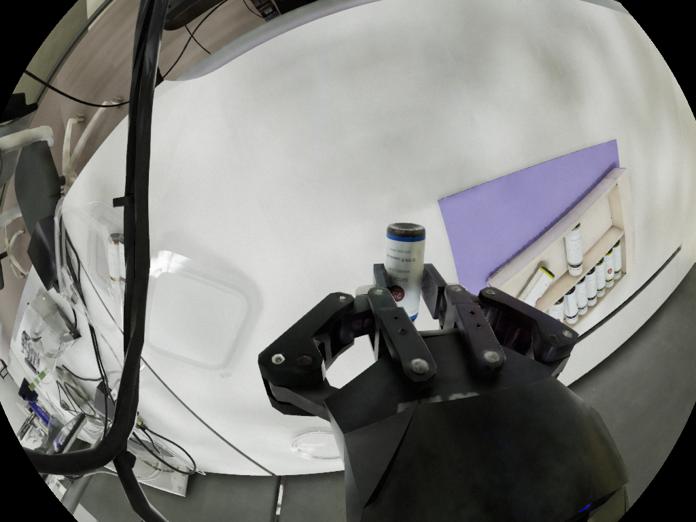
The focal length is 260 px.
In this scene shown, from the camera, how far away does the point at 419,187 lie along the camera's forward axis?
0.24 meters

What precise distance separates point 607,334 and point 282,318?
64.8cm

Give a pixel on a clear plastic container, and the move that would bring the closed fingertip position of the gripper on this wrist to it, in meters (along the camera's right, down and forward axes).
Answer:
(184, 327), offset (-0.238, 0.073, 0.097)

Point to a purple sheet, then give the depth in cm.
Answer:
(537, 205), 24.4 cm

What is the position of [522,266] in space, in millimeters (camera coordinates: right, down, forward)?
(197, 7, 247)

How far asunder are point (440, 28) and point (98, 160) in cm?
44.4

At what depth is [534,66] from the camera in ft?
0.59

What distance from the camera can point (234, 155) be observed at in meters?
0.23

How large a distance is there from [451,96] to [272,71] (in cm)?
17.6

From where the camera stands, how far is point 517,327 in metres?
0.10

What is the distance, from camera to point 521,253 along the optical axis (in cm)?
26.5

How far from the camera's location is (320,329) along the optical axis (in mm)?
100

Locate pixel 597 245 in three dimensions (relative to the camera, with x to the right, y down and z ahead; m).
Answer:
(0.368, -0.024, 0.255)

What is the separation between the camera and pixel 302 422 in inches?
15.07

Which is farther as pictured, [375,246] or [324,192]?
[375,246]

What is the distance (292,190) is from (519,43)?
314 mm

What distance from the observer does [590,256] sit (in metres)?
0.26

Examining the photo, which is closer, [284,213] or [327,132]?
[327,132]

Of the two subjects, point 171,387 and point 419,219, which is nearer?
point 419,219
